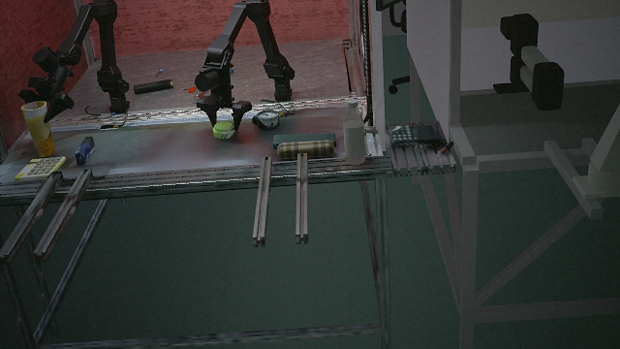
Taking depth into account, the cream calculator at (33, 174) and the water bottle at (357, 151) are 1.00 m apart.
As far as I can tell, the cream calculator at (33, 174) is 2.27 m from the camera.
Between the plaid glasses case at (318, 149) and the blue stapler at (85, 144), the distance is 0.76 m.
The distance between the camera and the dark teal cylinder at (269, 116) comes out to 2.46 m.
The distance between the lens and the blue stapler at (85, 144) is 2.37 m.
